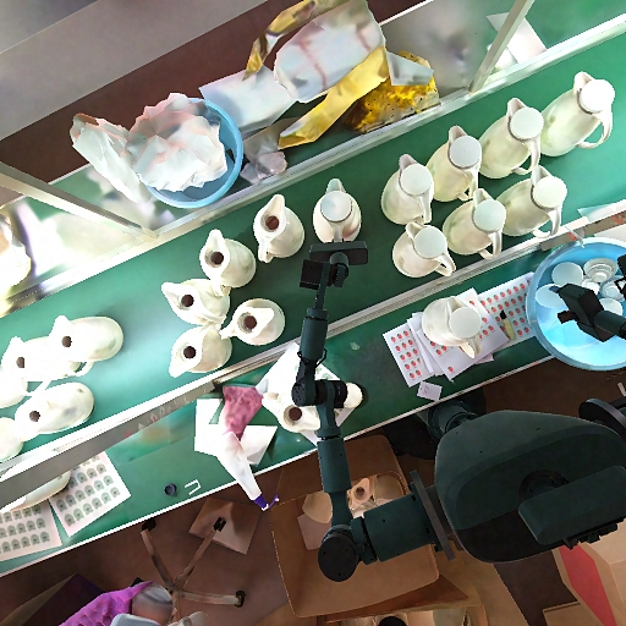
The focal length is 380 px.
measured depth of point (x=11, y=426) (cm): 131.6
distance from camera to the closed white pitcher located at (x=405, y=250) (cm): 108.3
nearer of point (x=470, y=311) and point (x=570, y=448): point (x=570, y=448)
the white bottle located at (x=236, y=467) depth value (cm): 119.5
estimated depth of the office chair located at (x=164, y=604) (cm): 153.3
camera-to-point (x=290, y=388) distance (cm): 114.0
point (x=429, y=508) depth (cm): 68.9
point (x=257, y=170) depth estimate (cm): 127.3
